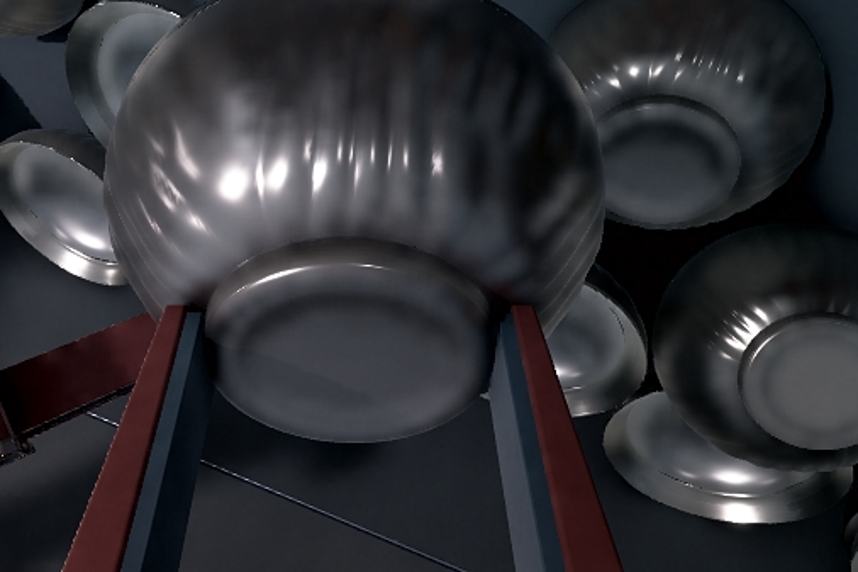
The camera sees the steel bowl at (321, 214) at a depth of 12.1 cm.
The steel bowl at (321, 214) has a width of 8.2 cm.
